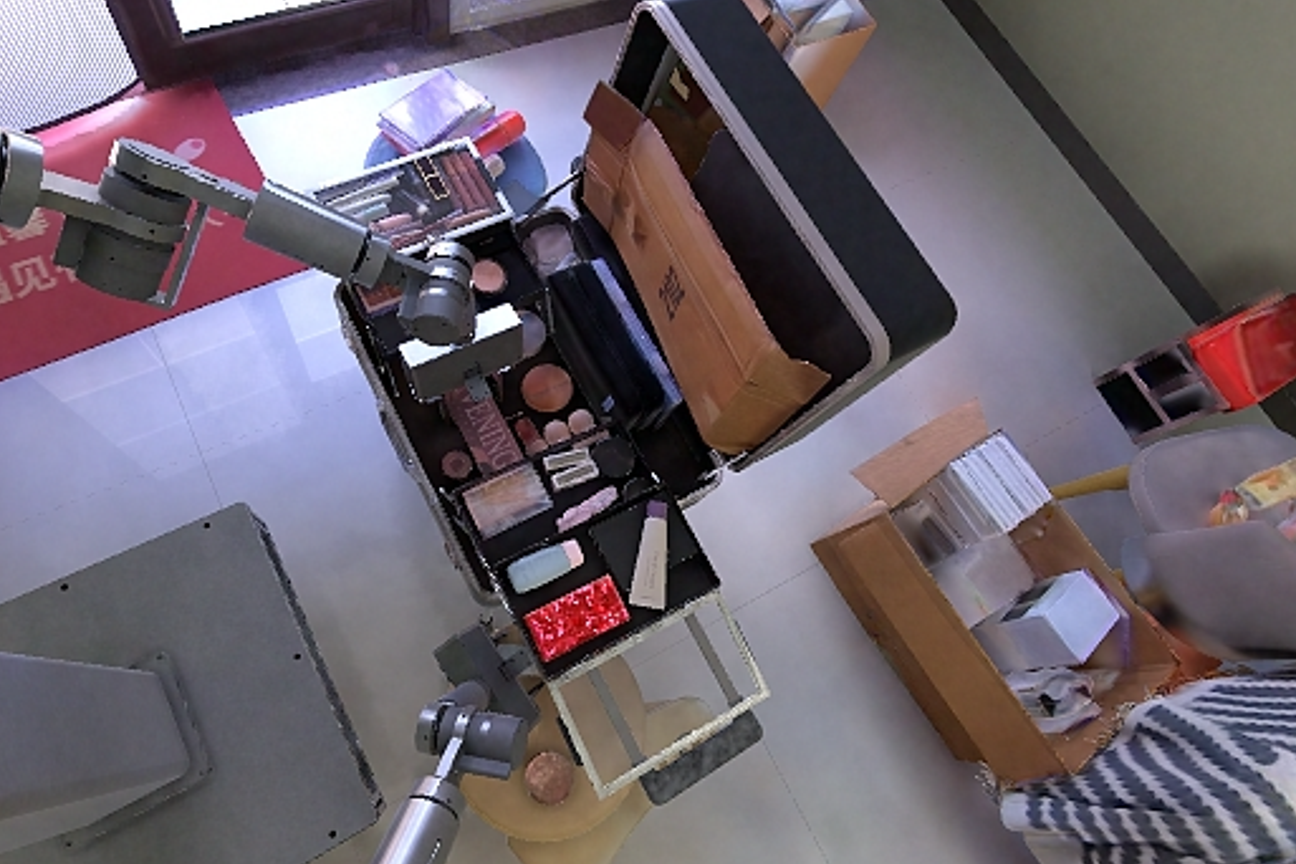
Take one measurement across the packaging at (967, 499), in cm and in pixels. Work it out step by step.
Actual size ≈ 15.4 cm
Opposite edges: (947, 470), (994, 537)
Apparent size = √((994 − 947)² + (537 − 470)²) = 82 px
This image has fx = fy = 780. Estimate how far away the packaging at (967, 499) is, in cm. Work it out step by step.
Distance = focal length × actual size ÷ apparent size = 780 × 15.4 ÷ 82 = 146.5 cm
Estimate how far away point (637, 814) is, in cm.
124.1
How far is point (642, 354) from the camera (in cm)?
115.7
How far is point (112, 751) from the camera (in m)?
0.845
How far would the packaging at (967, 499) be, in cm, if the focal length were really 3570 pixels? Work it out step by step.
Distance = focal length × actual size ÷ apparent size = 3570 × 15.4 ÷ 82 = 670.5 cm
